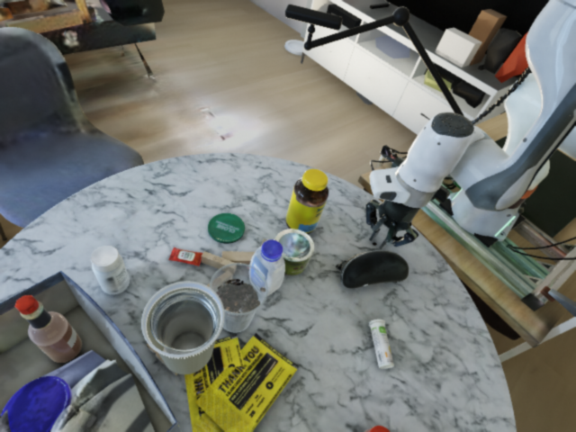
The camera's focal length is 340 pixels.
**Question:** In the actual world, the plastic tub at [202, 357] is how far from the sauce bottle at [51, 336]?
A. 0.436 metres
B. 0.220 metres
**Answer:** B

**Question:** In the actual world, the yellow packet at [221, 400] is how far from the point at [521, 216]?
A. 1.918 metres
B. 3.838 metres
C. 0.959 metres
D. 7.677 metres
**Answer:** C

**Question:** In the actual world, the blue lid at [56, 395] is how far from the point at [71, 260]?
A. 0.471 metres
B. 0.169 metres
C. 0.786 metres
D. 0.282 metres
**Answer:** D

